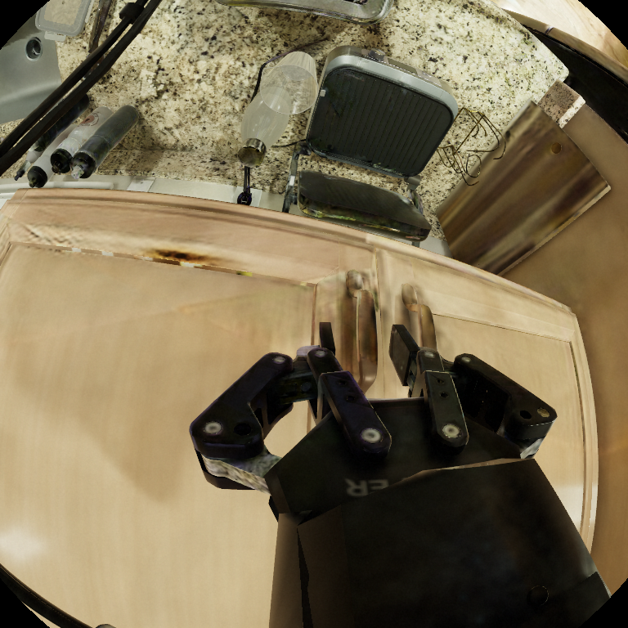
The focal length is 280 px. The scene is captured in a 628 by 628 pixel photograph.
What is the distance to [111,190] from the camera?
0.224 metres

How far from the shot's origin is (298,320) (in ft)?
0.703

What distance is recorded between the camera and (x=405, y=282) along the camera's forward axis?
0.815 feet

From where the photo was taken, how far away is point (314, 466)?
0.071m

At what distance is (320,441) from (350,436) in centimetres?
1.1

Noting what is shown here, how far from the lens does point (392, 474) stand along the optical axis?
67 mm

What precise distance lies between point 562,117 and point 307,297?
715 millimetres

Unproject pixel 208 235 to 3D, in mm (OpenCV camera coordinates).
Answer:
(-85, -63, 213)

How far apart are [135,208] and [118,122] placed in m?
0.533

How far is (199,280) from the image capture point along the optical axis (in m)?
0.205

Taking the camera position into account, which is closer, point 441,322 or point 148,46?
point 441,322

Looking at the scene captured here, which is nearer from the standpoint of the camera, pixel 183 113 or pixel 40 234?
pixel 40 234

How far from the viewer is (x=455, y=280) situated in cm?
27.1

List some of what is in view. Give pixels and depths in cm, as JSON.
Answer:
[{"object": "black appliance", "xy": [362, 96], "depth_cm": 44.1}, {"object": "grey water bottle", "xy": [96, 145], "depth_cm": 40.5}, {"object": "plastic cup", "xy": [294, 63], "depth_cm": 33.4}]

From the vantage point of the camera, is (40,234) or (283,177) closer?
(40,234)

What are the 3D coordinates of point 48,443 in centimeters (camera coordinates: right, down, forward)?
(-18.6, 9.1, 12.0)

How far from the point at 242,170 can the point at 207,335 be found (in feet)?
2.072

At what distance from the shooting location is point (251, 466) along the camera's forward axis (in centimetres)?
7.6
